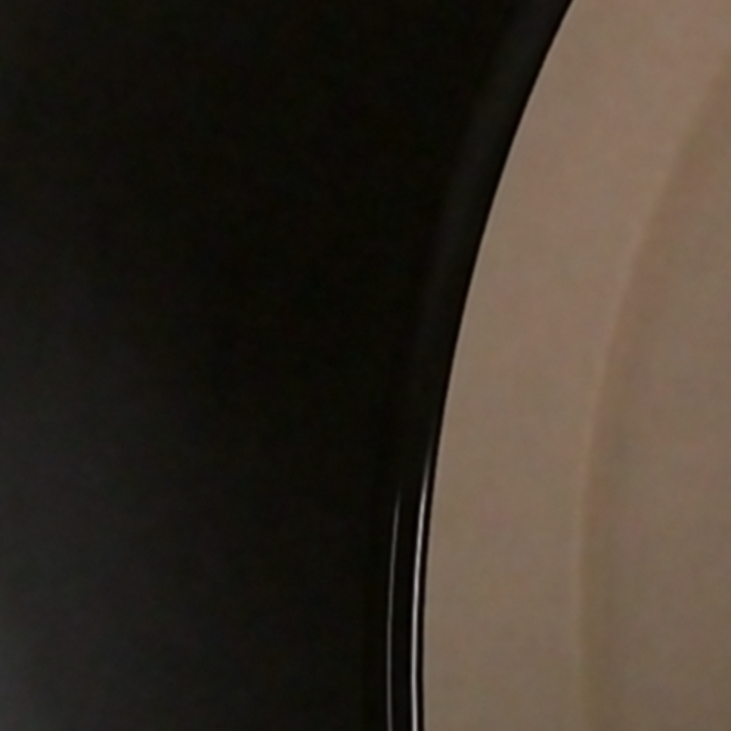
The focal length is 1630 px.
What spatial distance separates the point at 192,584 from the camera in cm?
19.1

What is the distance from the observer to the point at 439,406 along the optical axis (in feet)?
0.456

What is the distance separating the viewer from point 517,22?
14.2 cm

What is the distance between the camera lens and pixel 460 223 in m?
0.139

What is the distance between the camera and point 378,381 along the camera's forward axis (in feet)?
0.666

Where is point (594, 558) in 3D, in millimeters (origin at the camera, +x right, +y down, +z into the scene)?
(25, 21, 177)

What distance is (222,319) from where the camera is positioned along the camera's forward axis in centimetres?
19.0

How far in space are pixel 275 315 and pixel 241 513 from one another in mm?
24

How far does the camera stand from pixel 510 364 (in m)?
0.149

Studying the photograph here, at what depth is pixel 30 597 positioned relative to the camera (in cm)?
18.0

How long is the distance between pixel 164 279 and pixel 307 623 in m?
0.046

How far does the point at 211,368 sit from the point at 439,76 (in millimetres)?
48

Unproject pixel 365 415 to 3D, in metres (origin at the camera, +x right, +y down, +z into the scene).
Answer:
(0.000, 0.006, 0.202)

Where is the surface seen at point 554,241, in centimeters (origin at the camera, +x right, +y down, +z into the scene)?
(1.8, -1.2, 15.3)

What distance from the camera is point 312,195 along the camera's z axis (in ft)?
0.641

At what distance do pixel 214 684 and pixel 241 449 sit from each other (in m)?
0.027
